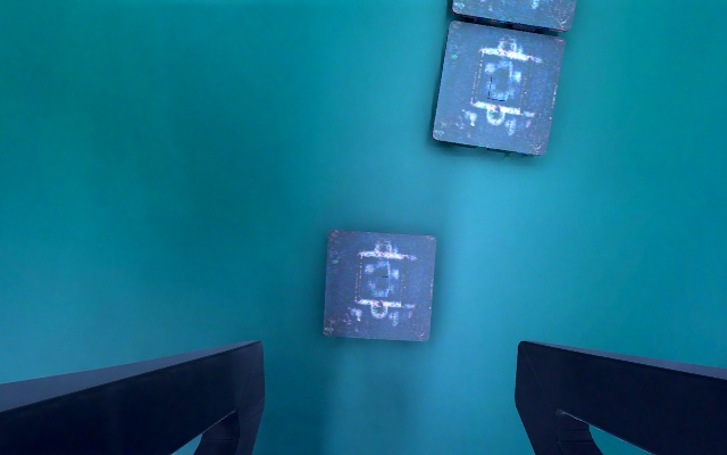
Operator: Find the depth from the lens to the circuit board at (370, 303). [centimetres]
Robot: 12.2 centimetres
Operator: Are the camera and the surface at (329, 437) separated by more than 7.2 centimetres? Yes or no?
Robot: yes
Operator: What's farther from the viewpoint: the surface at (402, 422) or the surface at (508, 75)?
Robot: the surface at (402, 422)
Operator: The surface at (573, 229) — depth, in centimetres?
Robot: 12.4 centimetres
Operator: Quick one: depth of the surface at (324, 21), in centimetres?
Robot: 11.3 centimetres
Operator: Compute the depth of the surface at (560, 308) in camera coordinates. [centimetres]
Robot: 12.8 centimetres
